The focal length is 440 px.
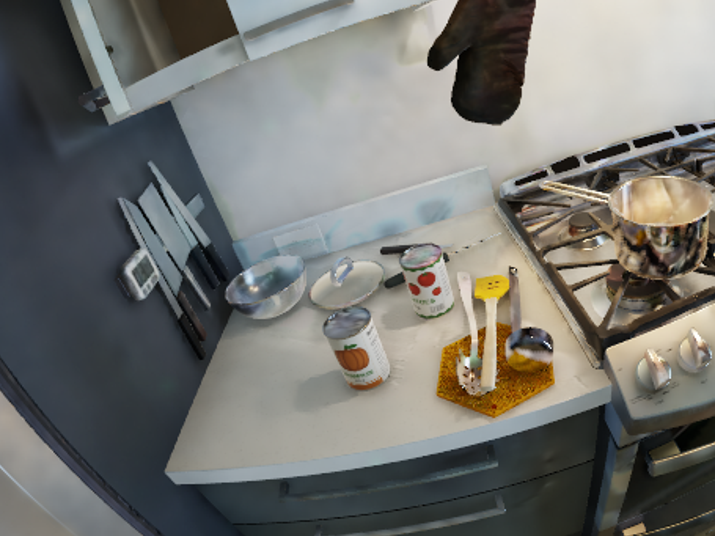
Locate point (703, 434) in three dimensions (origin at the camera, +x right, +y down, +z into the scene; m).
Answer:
(0.558, 0.279, 0.533)

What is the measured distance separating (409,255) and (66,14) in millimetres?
764

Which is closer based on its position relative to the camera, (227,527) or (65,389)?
(65,389)

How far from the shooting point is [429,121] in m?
0.985

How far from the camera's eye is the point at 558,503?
2.291ft

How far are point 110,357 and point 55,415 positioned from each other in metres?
0.148

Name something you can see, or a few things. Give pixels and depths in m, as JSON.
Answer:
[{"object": "steel saucepan", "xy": [657, 236], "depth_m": 0.522}, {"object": "refrigerator door", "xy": [33, 517], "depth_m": 0.394}, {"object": "yellow spatula", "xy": [492, 286], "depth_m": 0.769}, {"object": "dark brown oven mitt", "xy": [491, 0], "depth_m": 0.545}]

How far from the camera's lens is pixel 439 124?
98.8 centimetres

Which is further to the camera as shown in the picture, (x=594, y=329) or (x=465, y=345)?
(x=465, y=345)

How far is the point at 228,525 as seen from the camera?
2.433ft

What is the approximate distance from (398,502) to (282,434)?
9.09 inches

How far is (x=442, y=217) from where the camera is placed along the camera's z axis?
1.081 m

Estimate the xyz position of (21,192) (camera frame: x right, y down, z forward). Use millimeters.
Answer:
(-456, -94, 475)

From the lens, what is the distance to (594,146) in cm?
100.0

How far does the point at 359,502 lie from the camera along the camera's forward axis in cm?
67.4

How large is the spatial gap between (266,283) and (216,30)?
611 millimetres

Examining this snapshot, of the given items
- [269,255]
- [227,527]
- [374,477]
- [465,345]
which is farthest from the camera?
[269,255]

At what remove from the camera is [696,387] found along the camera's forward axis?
44.3 centimetres
